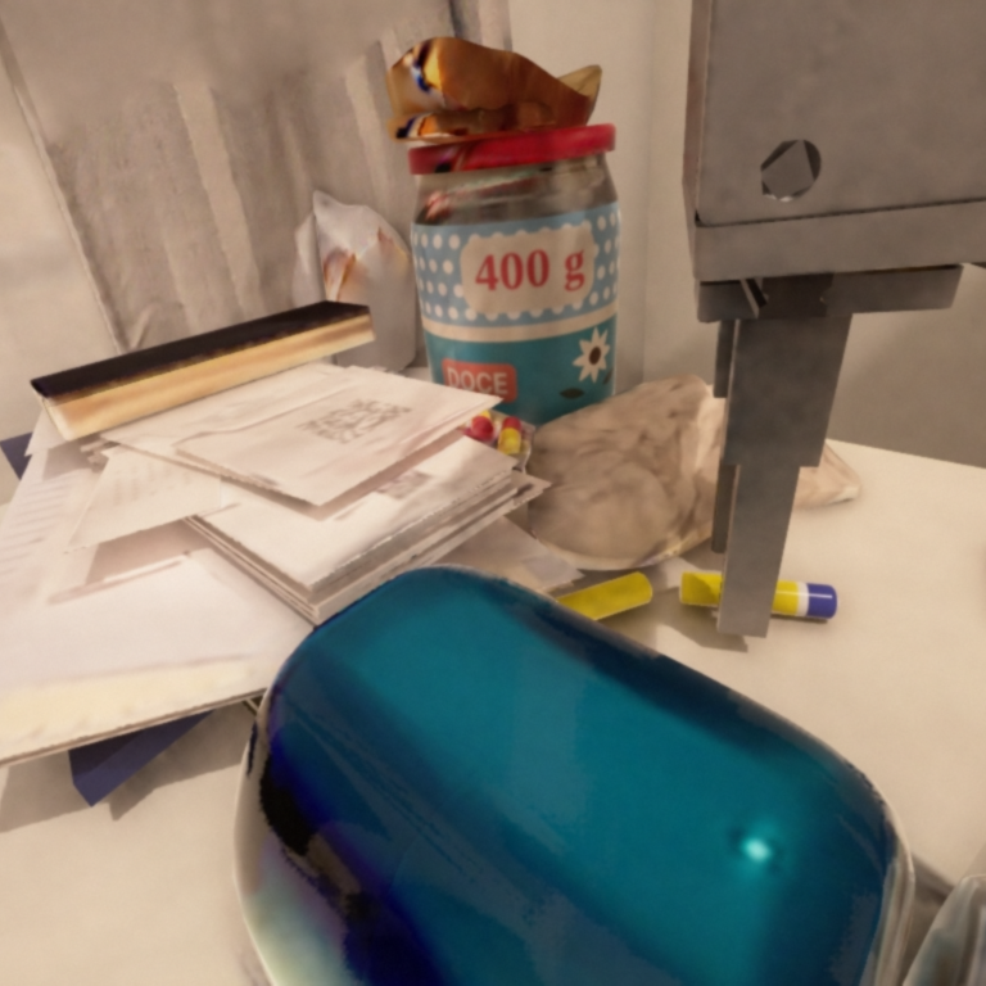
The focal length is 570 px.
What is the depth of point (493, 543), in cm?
19.8
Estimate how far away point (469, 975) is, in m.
0.063
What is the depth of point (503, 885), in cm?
6.6
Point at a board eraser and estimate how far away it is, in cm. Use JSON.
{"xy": [114, 381], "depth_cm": 21.1}
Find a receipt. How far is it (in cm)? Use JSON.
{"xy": [310, 424], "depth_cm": 18.4}
